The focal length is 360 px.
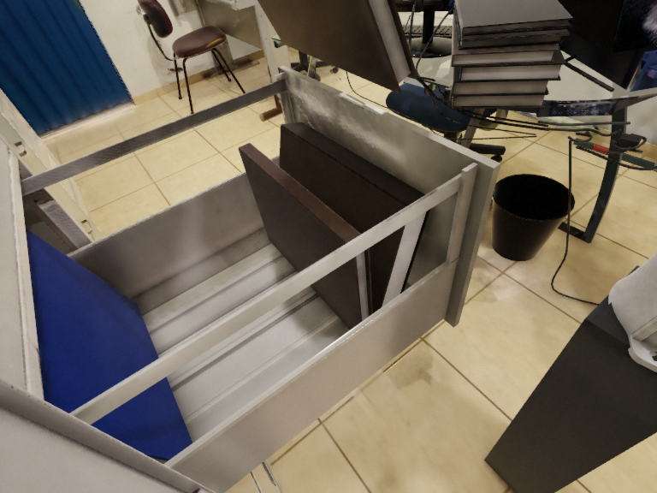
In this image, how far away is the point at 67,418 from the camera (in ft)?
0.523

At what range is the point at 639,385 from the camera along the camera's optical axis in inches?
18.65

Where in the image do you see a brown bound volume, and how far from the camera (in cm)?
(296,225), 52.9 cm

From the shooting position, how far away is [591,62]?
3.181 ft

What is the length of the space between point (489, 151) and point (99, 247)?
185.8 centimetres

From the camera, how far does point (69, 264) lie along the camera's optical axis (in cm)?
52.4

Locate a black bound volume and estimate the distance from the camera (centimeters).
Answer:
[504, 36], 78.2 centimeters

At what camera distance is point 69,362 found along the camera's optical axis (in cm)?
36.7

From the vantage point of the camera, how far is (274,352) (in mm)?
560

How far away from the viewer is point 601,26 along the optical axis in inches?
32.76

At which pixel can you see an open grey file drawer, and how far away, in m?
(263, 364), 0.547 m

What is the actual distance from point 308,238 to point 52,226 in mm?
407

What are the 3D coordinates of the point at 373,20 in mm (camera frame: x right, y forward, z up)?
(42, 337, 212)

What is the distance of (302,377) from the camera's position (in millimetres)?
399

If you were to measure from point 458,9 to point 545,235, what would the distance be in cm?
88.0

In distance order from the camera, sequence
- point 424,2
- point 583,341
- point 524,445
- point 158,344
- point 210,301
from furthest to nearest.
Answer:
point 424,2 → point 524,445 → point 210,301 → point 158,344 → point 583,341

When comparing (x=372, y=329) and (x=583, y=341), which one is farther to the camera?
(x=583, y=341)

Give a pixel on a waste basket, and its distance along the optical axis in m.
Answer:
[513, 207], 1.547 m

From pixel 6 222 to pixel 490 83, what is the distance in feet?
3.067

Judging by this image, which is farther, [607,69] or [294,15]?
[607,69]

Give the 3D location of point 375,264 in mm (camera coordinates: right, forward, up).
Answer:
(67, 513, -25)
